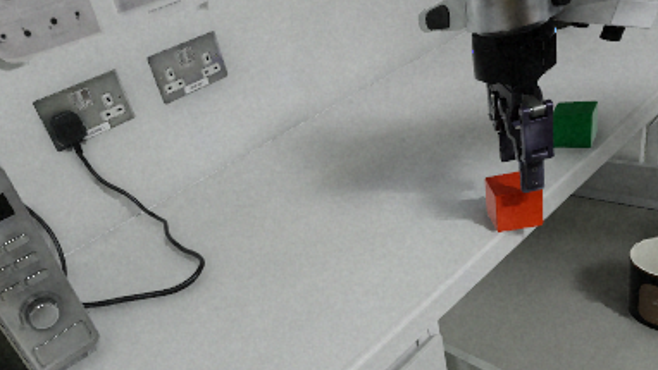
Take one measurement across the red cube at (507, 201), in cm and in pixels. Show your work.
Actual size ≈ 6.1 cm
Edge pixels: (486, 205), (542, 197)
Size in the image = √((542 - 486)² + (205 - 197)²) = 57 px
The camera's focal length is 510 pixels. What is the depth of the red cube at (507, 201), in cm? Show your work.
Distance = focal length · actual size / size in the image = 510 · 6.1 / 57 = 54.6 cm
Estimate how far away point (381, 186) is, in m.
0.77
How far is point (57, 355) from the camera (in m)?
0.57
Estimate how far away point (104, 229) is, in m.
0.90
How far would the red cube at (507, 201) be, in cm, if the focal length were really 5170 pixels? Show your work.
Distance = focal length · actual size / size in the image = 5170 · 6.1 / 57 = 553.3 cm
